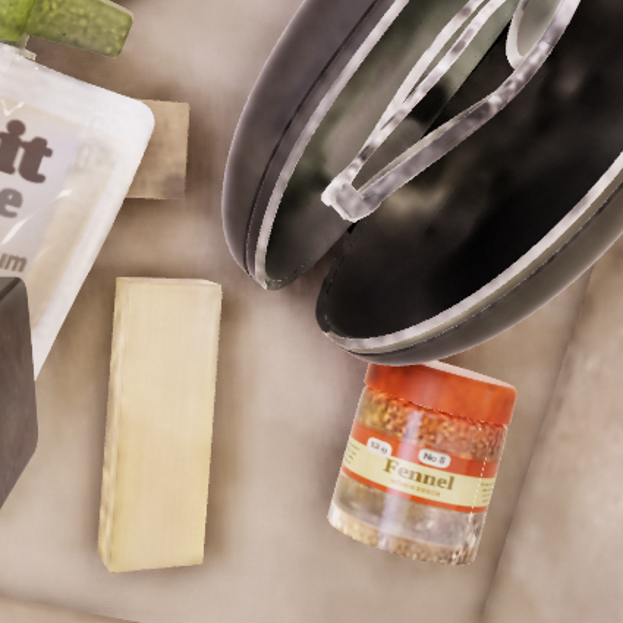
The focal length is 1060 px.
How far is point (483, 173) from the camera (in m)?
0.327
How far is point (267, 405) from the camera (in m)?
0.308
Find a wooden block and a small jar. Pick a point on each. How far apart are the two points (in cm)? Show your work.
Wooden block: at (151, 525), depth ≈ 27.8 cm
Small jar: at (399, 453), depth ≈ 28.6 cm
Offset in the image plane ≈ 6.7 cm
Depth offset = 28.6 - 27.8 = 0.8 cm
Distance = √(offset in the image plane² + depth offset²) = √(6.7² + 0.8²) = 6.7 cm
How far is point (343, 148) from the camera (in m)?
0.313
